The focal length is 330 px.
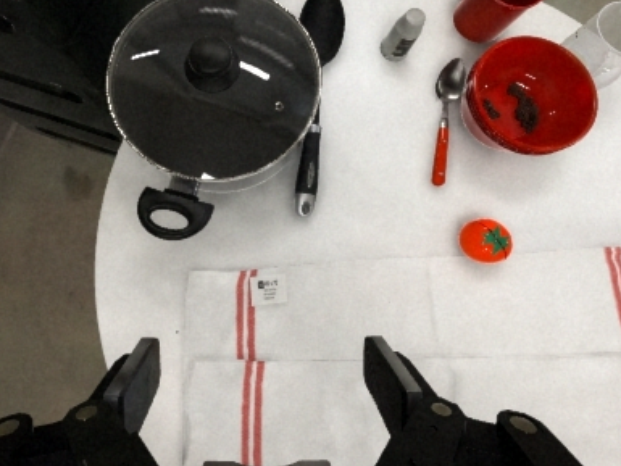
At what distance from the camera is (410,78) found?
0.52 metres

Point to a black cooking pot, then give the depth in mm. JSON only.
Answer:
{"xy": [183, 205], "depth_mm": 337}

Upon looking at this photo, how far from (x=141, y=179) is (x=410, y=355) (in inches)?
17.10

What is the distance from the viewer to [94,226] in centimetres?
106.9

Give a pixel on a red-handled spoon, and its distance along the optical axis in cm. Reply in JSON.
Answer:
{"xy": [452, 79], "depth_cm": 52.3}

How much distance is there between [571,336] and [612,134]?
1.008 feet

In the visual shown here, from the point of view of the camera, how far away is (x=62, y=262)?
3.415 feet

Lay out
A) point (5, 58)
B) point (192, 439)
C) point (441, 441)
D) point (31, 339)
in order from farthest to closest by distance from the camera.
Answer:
point (31, 339), point (5, 58), point (192, 439), point (441, 441)

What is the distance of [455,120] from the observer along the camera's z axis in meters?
0.53

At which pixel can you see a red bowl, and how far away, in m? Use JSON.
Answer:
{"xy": [563, 120], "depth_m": 0.507}

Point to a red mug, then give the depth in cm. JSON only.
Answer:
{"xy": [497, 12], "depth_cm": 48.2}

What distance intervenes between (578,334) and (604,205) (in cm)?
18.9

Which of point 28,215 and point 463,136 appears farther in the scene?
point 28,215

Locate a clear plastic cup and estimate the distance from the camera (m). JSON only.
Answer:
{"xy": [610, 52], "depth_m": 0.485}

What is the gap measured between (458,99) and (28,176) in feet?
4.41

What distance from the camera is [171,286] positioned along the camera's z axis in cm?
43.1

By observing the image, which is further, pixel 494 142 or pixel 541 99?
pixel 541 99

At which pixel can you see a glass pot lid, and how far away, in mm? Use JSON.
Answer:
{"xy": [252, 94], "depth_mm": 340}

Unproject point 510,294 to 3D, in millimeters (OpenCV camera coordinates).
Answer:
(258, 75, 516)

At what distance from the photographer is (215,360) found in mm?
431

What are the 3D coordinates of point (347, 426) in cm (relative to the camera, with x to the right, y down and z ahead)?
(3.5, 23.5, 45.7)

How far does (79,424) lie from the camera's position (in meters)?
0.09

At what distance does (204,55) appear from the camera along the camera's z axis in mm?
302
